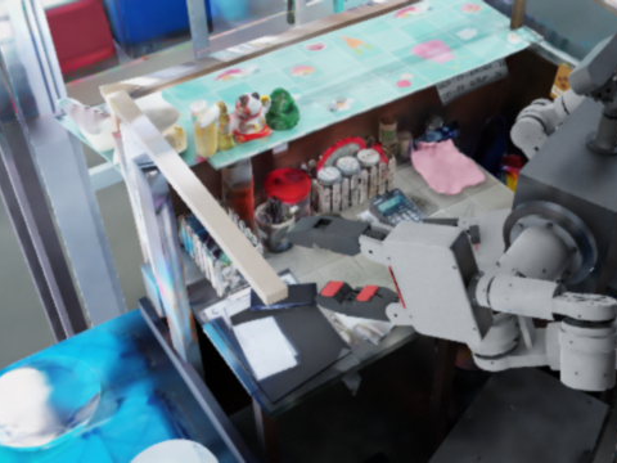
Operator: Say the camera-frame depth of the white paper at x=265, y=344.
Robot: approximately 1.87 meters
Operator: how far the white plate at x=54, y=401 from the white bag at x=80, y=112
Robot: approximately 0.68 meters
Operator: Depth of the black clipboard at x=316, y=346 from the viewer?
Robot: approximately 1.86 meters
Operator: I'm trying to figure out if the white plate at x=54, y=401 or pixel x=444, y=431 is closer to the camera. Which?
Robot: the white plate at x=54, y=401
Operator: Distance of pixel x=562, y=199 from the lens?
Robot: approximately 1.39 meters
